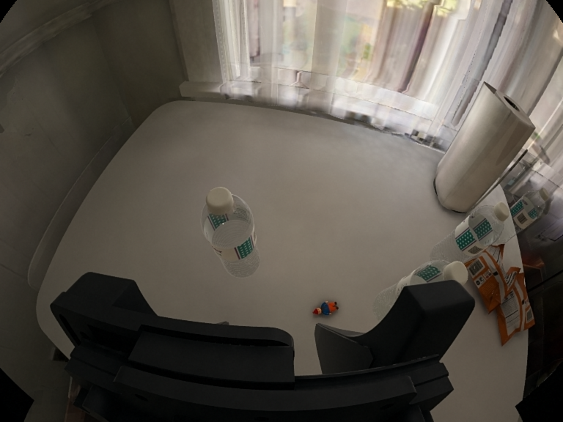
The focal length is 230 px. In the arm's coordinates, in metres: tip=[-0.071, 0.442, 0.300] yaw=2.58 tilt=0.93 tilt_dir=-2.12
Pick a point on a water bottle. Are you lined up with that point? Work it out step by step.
Water bottle: at (234, 247)
Where the gripper would land, going straight down: (275, 336)
Error right in the image ≈ -0.049 m
Error up in the image ≈ 0.096 m
Image right, in the arm's axes = (cos(yaw), sin(yaw)) = (cos(2.58), sin(2.58)) = (-0.846, 0.533)
Image up, in the arm's axes = (-sin(yaw), cos(yaw)) = (-0.533, -0.846)
Move = error right × image right + error up × image up = -0.049 × (-0.846, 0.533) + 0.096 × (-0.533, -0.846) = (-0.010, -0.107) m
Goal = tip + move = (-0.071, 0.442) + (-0.010, -0.107) = (-0.081, 0.335) m
Length of the move = √((-0.010)² + (-0.107)²) = 0.107 m
Lined up (within 0.02 m)? 0.107 ≥ 0.02, so no
